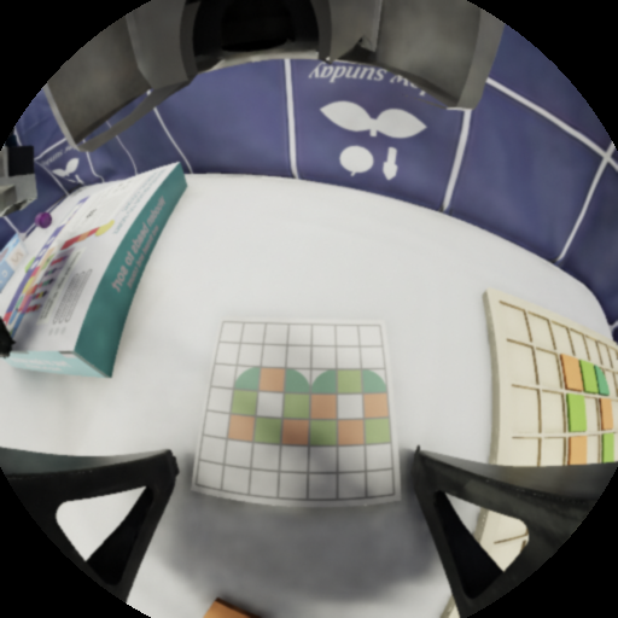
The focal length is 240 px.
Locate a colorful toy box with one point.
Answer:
(66, 334)

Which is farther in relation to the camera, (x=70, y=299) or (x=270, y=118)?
(x=270, y=118)

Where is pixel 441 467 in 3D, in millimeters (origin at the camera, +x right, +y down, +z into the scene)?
(40, 48, 54)

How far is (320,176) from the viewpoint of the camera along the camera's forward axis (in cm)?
21.1

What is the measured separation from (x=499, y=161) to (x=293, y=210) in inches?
7.26

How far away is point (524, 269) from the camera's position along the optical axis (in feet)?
0.503

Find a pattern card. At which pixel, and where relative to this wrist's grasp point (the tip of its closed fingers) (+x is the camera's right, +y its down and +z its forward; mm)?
[284, 433], offset (-4, -8, 19)

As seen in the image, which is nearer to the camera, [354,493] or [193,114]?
[354,493]

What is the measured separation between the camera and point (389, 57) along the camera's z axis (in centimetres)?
1.7

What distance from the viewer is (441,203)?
0.180 m

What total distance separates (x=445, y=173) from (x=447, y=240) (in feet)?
0.196

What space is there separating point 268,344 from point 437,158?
0.192 m

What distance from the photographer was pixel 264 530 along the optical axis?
0.067 m

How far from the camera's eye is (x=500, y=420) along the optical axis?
0.268ft

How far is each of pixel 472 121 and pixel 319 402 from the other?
0.717 feet

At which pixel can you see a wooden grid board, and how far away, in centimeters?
[520,325], 11.5 centimeters

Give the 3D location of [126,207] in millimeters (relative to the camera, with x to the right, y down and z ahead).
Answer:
(-156, -87, 148)

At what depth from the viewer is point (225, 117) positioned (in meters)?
0.168

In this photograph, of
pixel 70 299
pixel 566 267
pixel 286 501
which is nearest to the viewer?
pixel 286 501

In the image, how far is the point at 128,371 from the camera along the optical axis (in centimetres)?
10.5
